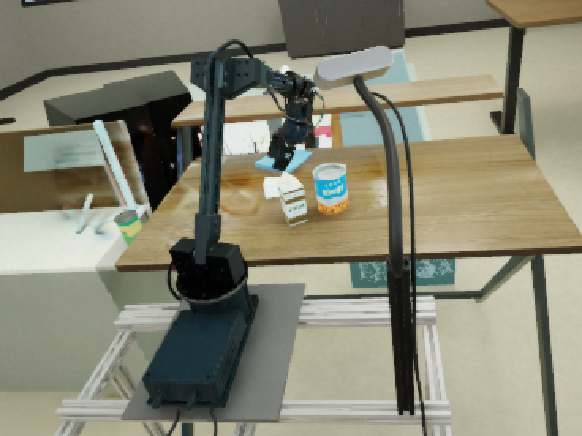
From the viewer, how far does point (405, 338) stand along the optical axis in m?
0.415

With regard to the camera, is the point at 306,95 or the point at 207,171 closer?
the point at 207,171

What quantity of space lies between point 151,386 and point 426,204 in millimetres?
566

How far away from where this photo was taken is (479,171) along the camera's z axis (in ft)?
2.919

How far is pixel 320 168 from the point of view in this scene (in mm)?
858

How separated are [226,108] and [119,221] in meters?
0.411

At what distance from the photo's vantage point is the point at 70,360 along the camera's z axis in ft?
4.751

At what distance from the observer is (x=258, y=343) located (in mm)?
615

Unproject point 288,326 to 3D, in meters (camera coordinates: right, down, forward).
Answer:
(-0.002, 0.156, 0.630)

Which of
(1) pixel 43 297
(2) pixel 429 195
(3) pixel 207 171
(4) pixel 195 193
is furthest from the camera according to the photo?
(1) pixel 43 297

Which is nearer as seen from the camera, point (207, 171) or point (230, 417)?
point (230, 417)

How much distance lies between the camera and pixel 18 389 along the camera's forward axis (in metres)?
1.595

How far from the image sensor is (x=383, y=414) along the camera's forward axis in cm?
49.5

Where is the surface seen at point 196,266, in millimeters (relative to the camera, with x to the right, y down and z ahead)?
(-127, 66, 610)

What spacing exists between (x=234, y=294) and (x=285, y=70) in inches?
15.79

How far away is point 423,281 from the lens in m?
1.616

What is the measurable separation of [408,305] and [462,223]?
0.424 m
